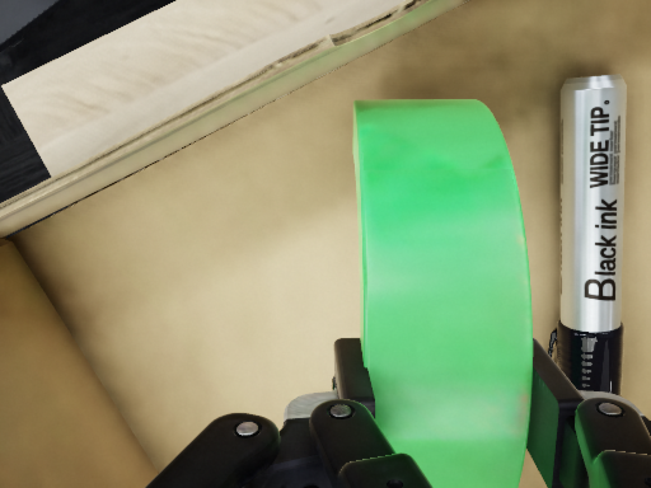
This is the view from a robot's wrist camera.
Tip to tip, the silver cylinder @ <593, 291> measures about 8.9 cm.
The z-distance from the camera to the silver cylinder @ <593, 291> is 21.7 cm.
